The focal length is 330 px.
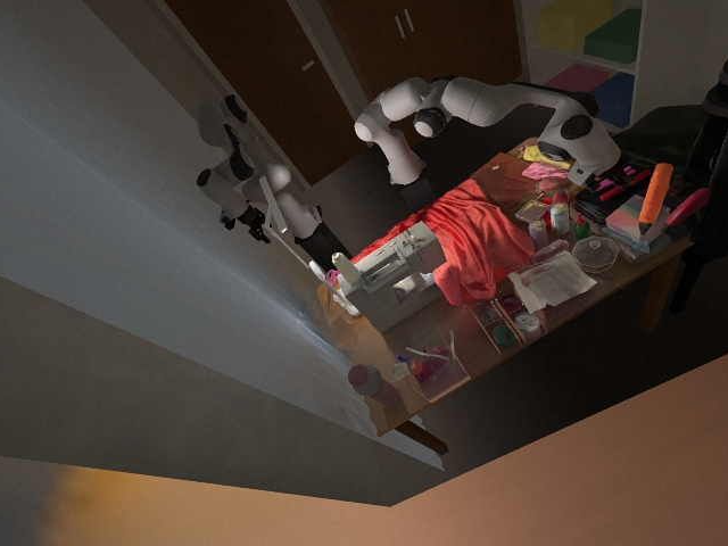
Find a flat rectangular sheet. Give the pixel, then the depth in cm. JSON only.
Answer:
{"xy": [496, 181], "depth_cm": 145.2}

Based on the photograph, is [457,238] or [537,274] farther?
[457,238]

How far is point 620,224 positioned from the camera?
0.968m

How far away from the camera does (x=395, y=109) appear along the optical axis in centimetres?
118.7

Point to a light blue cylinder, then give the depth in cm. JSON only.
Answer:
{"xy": [556, 207], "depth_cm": 109.8}

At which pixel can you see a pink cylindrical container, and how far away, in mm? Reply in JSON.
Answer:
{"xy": [367, 374], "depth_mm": 944}

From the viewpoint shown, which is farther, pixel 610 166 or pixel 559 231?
pixel 559 231

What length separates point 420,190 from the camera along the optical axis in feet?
5.233

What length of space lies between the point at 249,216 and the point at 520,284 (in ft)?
3.211

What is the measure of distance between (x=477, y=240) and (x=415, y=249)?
27.4 centimetres

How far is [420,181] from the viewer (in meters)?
1.557

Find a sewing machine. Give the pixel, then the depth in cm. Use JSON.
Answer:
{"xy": [385, 289], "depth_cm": 112.2}

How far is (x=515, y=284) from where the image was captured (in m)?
1.050

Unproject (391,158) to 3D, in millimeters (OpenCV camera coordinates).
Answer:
(126, -519, 1479)

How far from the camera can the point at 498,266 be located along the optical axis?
44.83 inches

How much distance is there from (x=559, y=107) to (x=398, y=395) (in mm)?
1005

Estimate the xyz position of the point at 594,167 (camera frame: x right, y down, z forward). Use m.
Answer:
(0.639, -0.292, 0.915)

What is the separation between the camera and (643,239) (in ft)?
3.070

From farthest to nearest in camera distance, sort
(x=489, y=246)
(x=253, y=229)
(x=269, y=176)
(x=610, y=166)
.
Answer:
(x=269, y=176) → (x=253, y=229) → (x=489, y=246) → (x=610, y=166)

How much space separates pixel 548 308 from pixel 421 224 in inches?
18.59

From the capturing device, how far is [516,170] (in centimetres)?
143.4
